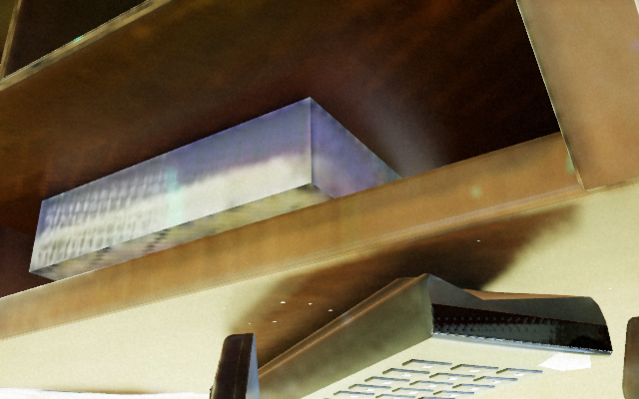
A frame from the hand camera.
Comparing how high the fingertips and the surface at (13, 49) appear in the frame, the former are lower.
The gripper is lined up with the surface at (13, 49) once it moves 6.4 inches to the left and 2.6 inches up.
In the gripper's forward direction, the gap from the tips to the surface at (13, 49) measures 6.6 inches.
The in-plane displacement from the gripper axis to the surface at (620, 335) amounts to 3.1 inches to the right and 1.2 inches down.
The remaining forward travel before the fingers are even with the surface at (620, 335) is 2.4 inches.
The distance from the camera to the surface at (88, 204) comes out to 14.4 inches.
